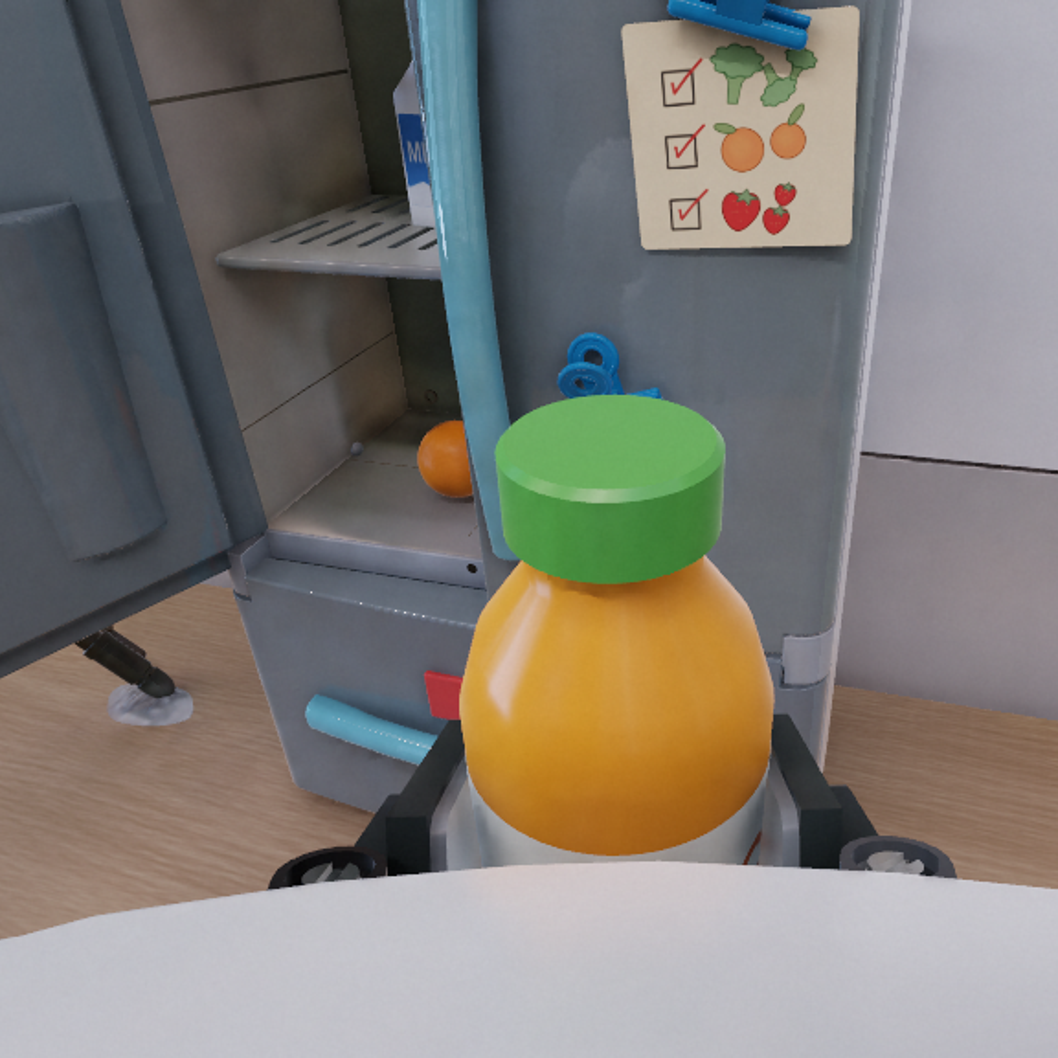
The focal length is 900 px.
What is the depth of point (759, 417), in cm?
39.9
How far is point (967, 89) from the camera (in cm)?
52.8
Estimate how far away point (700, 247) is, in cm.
36.3
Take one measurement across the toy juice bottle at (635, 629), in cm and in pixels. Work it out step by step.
Actual size: about 3.5 cm
Opposite edges: (474, 632), (756, 628)
Size in pixels = sqrt((756 - 474)^2 + (632 - 628)^2) = 282 px
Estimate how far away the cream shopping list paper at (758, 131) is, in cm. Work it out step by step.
Actual size: about 8.4 cm
Opposite edges: (631, 142), (855, 124)
Size in pixels = sqrt((855 - 631)^2 + (142 - 124)^2) = 225 px
Distance from the camera = focal length * actual size / size in pixels = 900 * 8.4 / 225 = 33.6 cm
